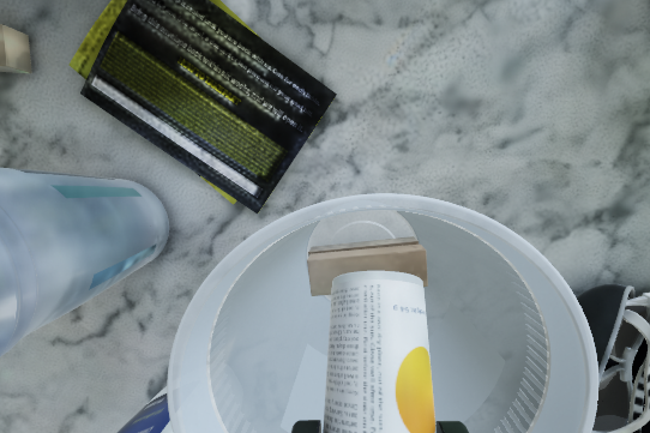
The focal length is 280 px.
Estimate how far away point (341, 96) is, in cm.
19.6
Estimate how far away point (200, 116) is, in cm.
19.3
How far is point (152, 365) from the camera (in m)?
0.227
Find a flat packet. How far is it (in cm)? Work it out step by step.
Location: (157, 80)
Endpoints: (112, 24), (298, 151)
Size in the image = sqrt((298 - 112)^2 + (151 - 24)^2) = 225 px
Real size ≈ 14.3 cm
Depth = focal length * real size / size in the image = 280 * 14.3 / 225 = 17.8 cm
